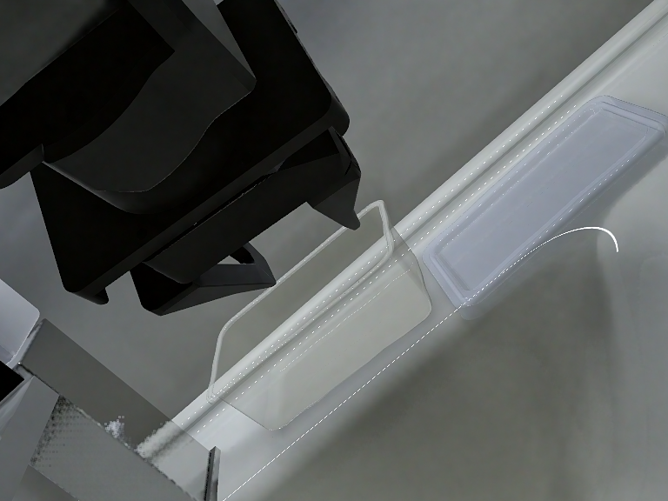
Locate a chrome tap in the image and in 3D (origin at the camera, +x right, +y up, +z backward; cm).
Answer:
[14,373], at (-15.8, -6.1, -40.1)

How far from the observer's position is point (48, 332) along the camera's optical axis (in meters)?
0.438

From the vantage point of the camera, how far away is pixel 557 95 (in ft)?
1.572

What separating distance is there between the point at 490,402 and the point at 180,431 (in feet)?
0.601

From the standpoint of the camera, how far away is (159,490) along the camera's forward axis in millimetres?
435

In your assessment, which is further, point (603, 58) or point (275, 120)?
point (603, 58)

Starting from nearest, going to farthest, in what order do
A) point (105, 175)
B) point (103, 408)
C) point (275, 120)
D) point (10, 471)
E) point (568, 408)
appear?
point (105, 175), point (275, 120), point (10, 471), point (568, 408), point (103, 408)

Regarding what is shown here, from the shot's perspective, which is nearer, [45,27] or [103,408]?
[45,27]

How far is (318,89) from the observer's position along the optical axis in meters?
0.236

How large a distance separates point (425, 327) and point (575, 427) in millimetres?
90

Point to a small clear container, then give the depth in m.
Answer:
(291, 330), 0.497 m

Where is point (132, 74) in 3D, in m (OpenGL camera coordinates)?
(-0.049, 0.043, -0.198)

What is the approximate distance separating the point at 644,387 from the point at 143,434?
0.855ft

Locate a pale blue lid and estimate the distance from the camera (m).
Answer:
[627, 136], 0.397 m

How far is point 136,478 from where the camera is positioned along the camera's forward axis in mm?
431

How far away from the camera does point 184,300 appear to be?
0.275 meters

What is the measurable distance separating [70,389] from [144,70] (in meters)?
0.264

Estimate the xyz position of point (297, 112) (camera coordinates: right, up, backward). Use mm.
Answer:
(-11, 40, -236)

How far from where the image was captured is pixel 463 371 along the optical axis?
41.1cm

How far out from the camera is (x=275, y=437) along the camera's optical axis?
0.452 metres
